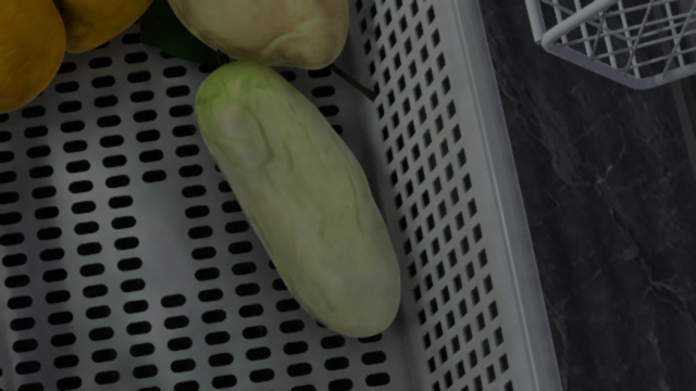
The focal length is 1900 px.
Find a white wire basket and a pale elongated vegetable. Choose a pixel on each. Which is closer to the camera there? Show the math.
White wire basket: pixel (593, 8), depth: about 51.1 cm
Pale elongated vegetable: pixel (297, 185), depth: about 78.2 cm
Comparison: 51.1 < 78.2
Closer to the camera: white wire basket
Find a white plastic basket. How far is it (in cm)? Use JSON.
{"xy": [481, 135], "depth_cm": 72.7}
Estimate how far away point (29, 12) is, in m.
0.783
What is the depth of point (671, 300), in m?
0.820
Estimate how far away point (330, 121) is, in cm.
83.4
